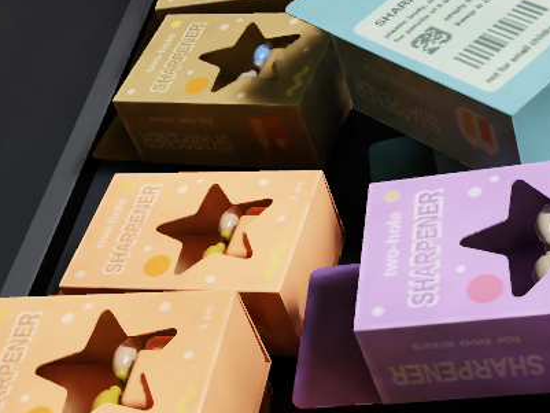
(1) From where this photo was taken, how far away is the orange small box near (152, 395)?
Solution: 293 millimetres.
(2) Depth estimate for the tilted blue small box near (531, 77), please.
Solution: 335 millimetres.
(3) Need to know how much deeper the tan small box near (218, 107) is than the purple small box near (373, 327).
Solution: 136 millimetres.
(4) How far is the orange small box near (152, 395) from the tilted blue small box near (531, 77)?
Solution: 137 millimetres.
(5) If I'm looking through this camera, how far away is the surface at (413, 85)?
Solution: 358 millimetres.
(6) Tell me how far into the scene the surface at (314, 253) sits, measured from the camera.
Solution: 377 millimetres.
